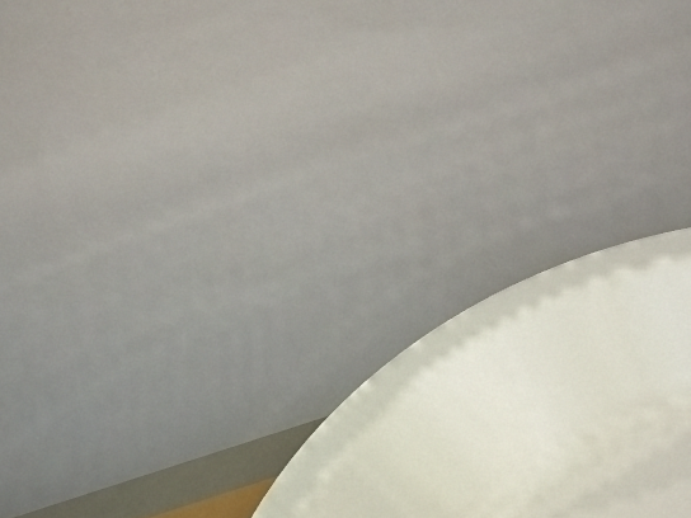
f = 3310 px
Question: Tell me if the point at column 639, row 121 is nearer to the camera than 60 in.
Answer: Yep

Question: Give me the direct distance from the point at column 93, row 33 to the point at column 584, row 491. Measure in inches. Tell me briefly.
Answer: My estimate is 5.4 in.

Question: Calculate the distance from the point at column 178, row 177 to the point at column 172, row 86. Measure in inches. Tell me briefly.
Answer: About 1.0 in, straight-line.

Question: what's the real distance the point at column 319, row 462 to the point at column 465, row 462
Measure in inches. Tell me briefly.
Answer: My estimate is 1.2 in.

